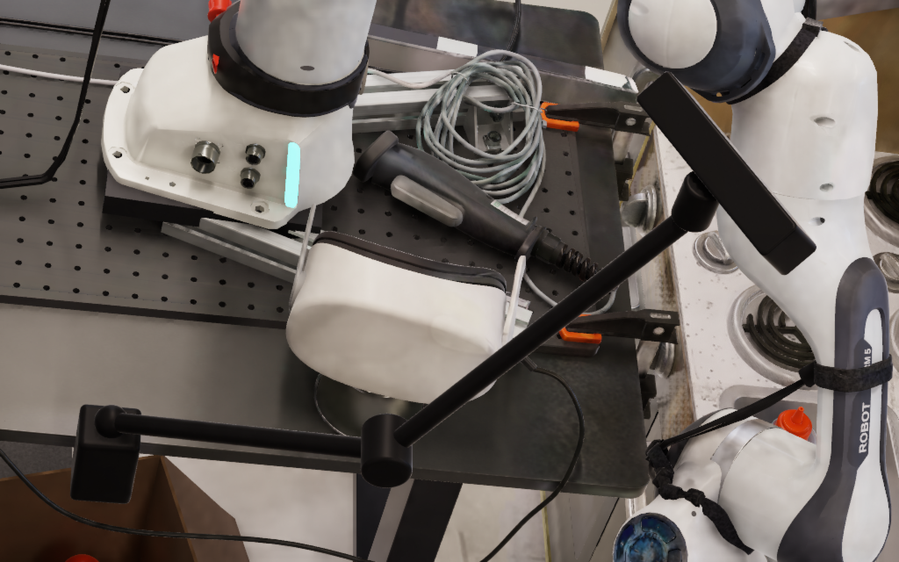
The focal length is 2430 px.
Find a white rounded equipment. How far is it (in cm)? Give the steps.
Pixel: (363, 340)
Endpoints: (381, 395), (416, 255)
Span in pixels = √((416 - 381)² + (395 - 255)²) = 144 px
Real span ≈ 12.0 cm
Distance from the camera = focal length × real span / span in pixels = 2430 × 12.0 / 144 = 202.5 cm
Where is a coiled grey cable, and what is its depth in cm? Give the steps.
Pixel: (457, 87)
Endpoints: (443, 84), (543, 150)
Span in pixels = √((543 - 443)² + (150 - 84)²) = 120 px
Real span ≈ 11.2 cm
Distance from the camera = focal length × real span / span in pixels = 2430 × 11.2 / 120 = 226.8 cm
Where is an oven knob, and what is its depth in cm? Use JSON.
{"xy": [639, 215], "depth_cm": 258.4}
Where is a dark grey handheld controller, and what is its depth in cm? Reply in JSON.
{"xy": [431, 191], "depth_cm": 219.9}
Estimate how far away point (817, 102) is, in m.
1.764
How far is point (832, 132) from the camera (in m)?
1.770
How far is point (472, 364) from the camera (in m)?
1.970
